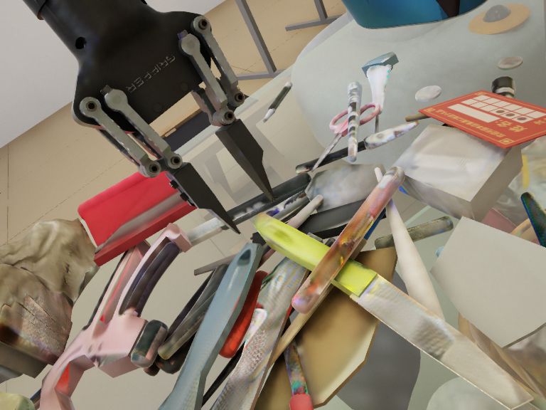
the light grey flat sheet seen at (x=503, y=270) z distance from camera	208 mm
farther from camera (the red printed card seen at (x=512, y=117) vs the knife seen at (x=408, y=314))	the red printed card
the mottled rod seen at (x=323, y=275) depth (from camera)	222 mm
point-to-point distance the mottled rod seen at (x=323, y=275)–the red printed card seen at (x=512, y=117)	163 mm
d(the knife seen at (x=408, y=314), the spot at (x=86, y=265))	291 mm
